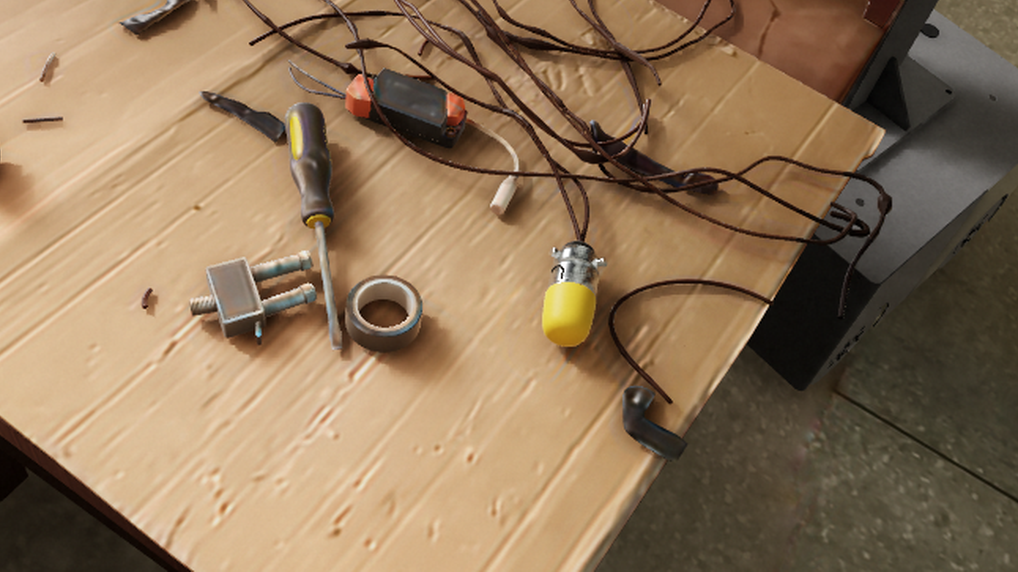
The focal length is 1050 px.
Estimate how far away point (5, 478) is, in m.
1.138
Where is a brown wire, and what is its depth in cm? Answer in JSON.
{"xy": [367, 46], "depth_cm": 66.5}
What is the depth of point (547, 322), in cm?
58.8
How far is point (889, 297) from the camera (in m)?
1.327
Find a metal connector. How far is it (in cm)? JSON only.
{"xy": [249, 315], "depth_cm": 56.1}
